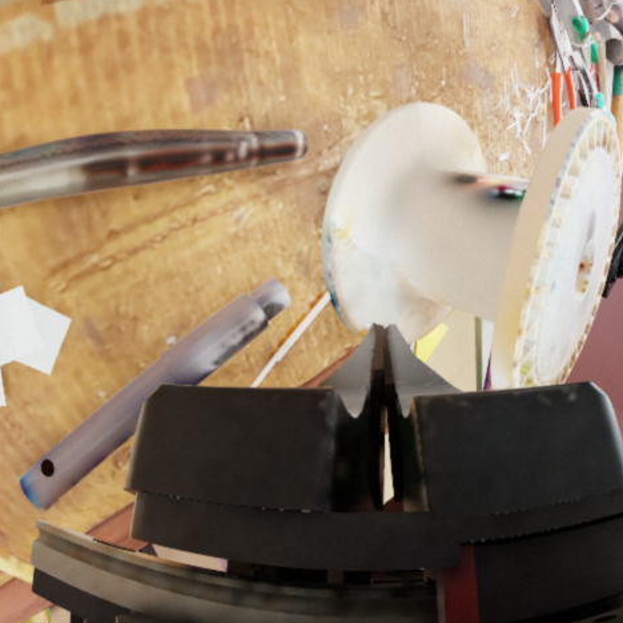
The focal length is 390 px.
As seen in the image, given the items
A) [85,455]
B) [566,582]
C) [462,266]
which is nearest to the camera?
[566,582]

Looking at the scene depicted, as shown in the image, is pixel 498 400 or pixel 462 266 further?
pixel 462 266

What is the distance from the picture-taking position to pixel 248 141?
0.108 metres

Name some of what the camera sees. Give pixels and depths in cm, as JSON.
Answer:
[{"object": "white paper square", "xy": [12, 312], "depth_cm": 9.0}, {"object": "orange handled wire cutters", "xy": [561, 55], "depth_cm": 21.1}, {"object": "dark brown rod", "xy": [59, 179], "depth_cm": 7.9}, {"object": "cream plastic spool", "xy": [386, 192], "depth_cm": 15.5}, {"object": "grey-purple rod", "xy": [99, 445], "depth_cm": 10.8}]

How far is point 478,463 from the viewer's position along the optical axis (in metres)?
0.030

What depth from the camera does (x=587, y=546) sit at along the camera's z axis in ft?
0.078

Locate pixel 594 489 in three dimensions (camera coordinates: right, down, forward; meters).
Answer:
(0.023, 0.016, 0.025)

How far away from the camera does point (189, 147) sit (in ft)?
0.317

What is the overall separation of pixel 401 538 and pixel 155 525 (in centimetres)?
2.2

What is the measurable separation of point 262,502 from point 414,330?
181mm

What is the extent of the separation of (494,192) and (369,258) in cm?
5.8

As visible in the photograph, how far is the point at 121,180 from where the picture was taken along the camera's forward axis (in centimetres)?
9.0

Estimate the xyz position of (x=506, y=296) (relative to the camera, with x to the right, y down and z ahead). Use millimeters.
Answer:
(51, -4, 93)

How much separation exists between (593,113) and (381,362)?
102mm

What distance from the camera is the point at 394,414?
0.085m

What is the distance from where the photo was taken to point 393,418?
0.085 m

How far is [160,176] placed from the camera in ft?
0.316

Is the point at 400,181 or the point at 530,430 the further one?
the point at 400,181
